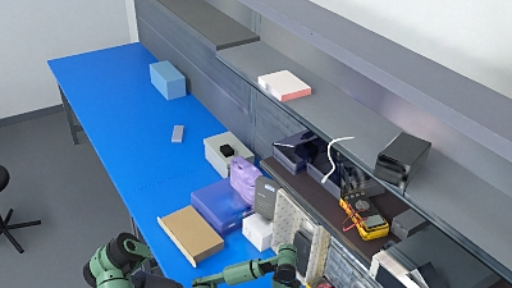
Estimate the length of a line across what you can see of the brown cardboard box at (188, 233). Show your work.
Physical size ≈ 17.0 cm
Edge pixels: (176, 244), (204, 221)
Size in pixels = √((204 − 176)² + (244 − 221)²) = 36 px
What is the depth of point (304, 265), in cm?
179.9
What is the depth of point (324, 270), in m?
1.823
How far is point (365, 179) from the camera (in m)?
1.489
